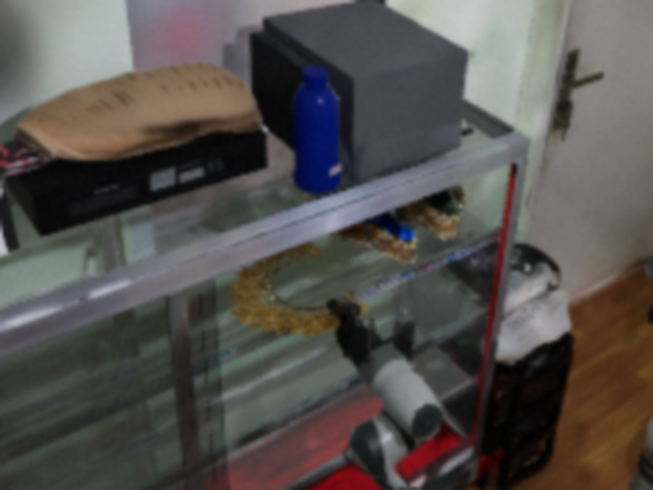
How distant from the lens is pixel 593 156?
2.830 meters

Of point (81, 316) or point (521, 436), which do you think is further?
point (521, 436)

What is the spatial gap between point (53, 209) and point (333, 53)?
0.583 metres

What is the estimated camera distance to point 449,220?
192.0 cm

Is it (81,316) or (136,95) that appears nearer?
(81,316)

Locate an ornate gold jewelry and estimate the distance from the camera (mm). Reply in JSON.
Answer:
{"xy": [267, 319], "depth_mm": 1714}

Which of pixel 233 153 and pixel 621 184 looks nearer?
pixel 233 153

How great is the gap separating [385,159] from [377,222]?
0.240 m

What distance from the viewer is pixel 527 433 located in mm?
2551

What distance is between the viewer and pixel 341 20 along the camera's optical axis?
1.754 m

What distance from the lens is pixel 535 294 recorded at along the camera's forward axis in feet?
7.883

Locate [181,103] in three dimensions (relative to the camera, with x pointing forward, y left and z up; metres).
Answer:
(1.551, 0.264, 0.267)

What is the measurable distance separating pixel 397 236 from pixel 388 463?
51.0 centimetres

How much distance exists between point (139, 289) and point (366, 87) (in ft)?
1.788

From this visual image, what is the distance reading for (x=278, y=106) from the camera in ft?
5.756

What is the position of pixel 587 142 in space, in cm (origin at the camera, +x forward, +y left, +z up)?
(276.3, -93.9, 36.5)

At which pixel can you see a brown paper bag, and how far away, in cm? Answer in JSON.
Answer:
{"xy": [142, 103], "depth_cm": 152.3}

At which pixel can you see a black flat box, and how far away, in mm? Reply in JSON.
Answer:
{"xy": [203, 159], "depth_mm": 1613}

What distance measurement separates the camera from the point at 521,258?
2.501 m

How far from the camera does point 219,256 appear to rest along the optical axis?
1.496m
